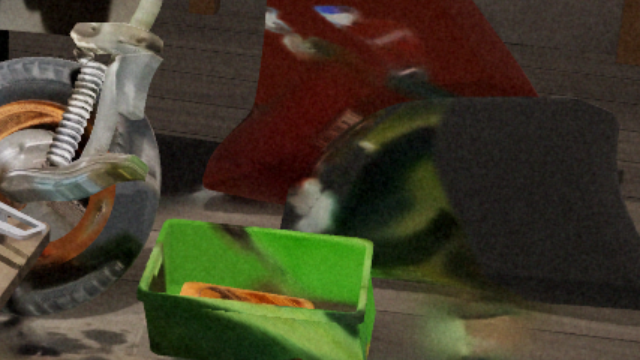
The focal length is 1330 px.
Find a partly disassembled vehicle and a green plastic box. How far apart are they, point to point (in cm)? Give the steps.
Partly disassembled vehicle: pixel (8, 137), depth ≈ 196.1 cm
Green plastic box: pixel (251, 336), depth ≈ 180.2 cm
Difference across the image ≈ 43.0 cm
Depth difference = 196.1 − 180.2 = 15.9 cm
Distance = √(difference across the image² + depth difference²) = √(43.0² + 15.9²) = 45.8 cm
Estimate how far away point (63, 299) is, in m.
1.920
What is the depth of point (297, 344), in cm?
179.5
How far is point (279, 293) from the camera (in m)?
2.024
